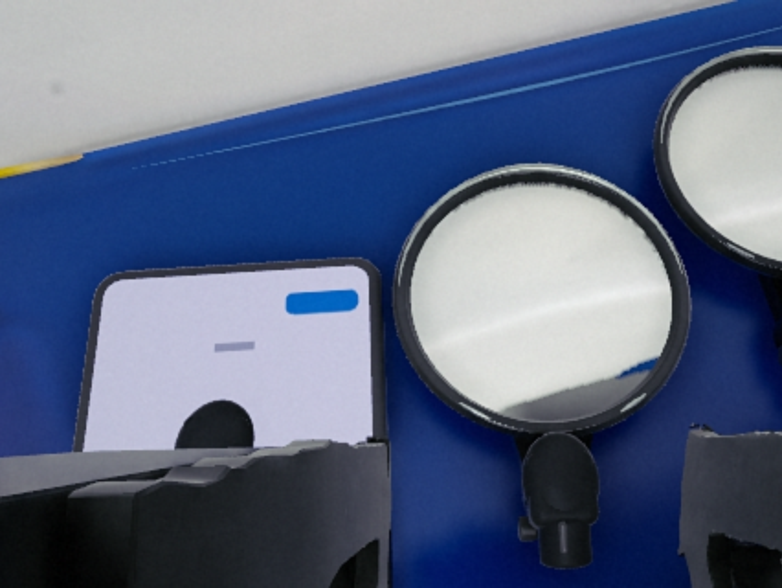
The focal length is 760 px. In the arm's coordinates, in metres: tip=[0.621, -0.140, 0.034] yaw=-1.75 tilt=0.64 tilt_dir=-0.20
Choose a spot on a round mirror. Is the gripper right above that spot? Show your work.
Round mirror: pixel (544, 305)
Where the gripper would land: (493, 566)
Offset right in the image ~ 0.014 m
Offset up in the image ~ 0.064 m
Image right, in the arm's axes = (cos(yaw), sin(yaw)) = (cos(-1.75), sin(-1.75)) = (-0.178, -0.984)
Image up, in the arm's axes = (-sin(yaw), cos(yaw)) = (0.984, -0.178)
Move = offset right * image right + offset up * image up = 0.014 * (-0.178, -0.984) + 0.064 * (0.984, -0.178) = (0.060, -0.025) m
New position = tip + move = (0.621, -0.140) + (0.060, -0.025) = (0.681, -0.165) m
Length of the move = sqrt(0.060**2 + (-0.025)**2) = 0.065 m
Lined up (within 0.02 m)? 0.065 >= 0.02, so no
